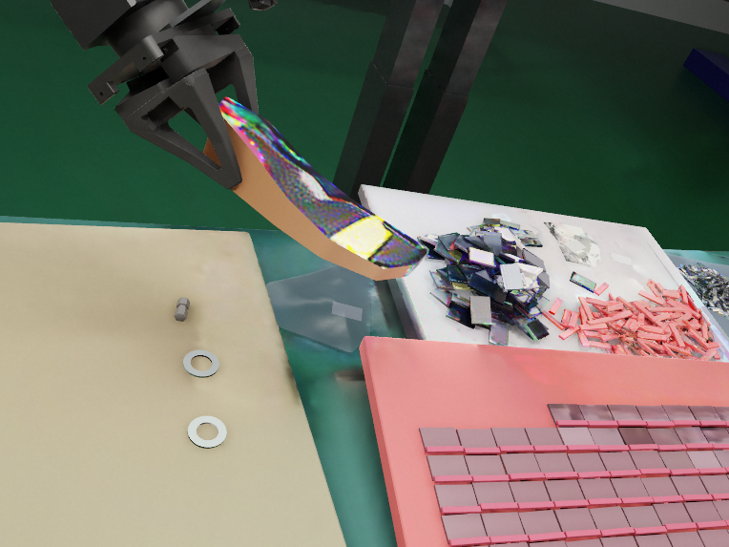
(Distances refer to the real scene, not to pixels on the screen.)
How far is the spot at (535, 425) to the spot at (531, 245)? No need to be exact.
12 inches.

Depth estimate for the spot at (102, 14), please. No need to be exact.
17 inches.

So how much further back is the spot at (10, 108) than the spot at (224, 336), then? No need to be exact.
61 inches.

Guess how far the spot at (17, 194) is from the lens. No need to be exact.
72 inches.

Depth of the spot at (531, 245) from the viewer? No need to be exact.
31 inches.

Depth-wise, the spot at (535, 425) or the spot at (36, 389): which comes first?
The spot at (36, 389).

